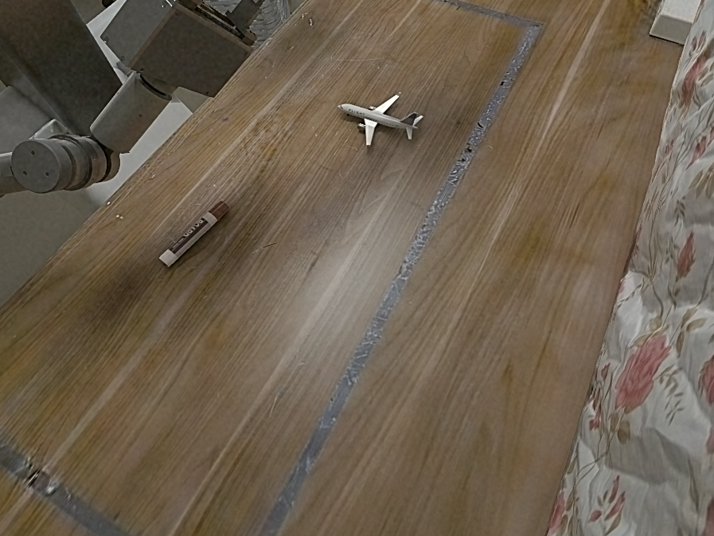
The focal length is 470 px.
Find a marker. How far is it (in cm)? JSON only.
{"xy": [210, 219], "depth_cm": 69.0}
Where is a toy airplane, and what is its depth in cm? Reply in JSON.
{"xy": [374, 117], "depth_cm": 77.8}
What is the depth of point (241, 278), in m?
0.659
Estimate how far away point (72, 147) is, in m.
0.510
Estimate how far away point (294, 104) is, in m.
0.829
